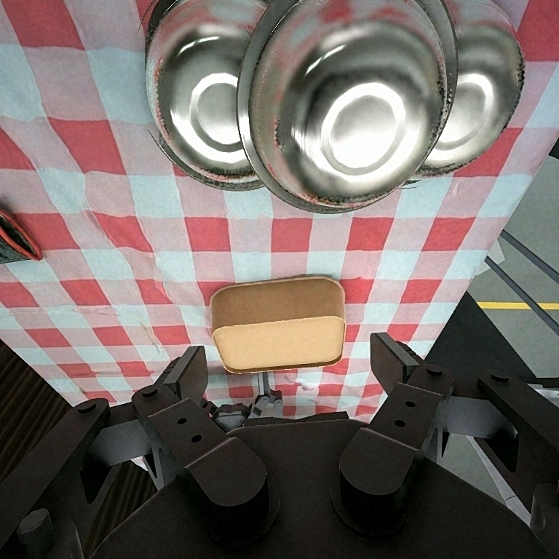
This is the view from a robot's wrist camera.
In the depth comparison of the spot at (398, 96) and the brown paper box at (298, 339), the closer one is the spot at (398, 96).
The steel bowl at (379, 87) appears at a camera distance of 13 cm.
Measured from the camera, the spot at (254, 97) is 16 cm away.
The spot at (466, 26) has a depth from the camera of 15 cm.
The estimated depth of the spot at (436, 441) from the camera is 8 cm.
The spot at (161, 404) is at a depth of 9 cm.
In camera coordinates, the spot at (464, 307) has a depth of 66 cm.
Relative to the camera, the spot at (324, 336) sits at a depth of 32 cm.
